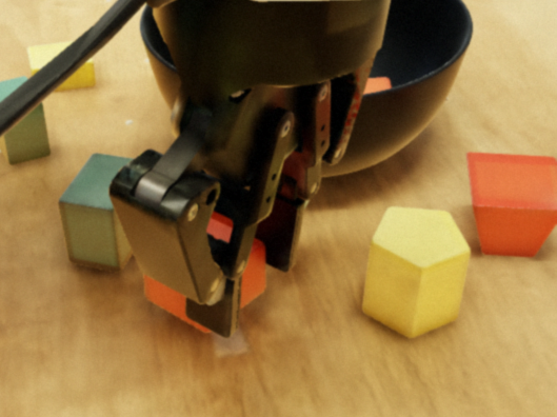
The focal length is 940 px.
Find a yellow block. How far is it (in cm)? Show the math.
Pixel: (414, 296)
Endpoints: (409, 337), (425, 209)
Size in the image = sqrt((425 - 409)**2 + (337 - 209)**2) = 129 px
Real size ~ 5.4 cm
Distance from the camera = focal length * real size / size in the image = 940 * 5.4 / 129 = 39.3 cm
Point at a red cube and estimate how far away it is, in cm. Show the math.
Pixel: (515, 229)
Endpoints: (511, 154), (511, 255)
Size in the image = 255 - 154 = 101 px
Real size ~ 4.8 cm
Distance from the camera = focal length * real size / size in the image = 940 * 4.8 / 101 = 44.7 cm
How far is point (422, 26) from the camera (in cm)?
53.3
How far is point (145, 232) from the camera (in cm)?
29.8
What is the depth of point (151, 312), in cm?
41.7
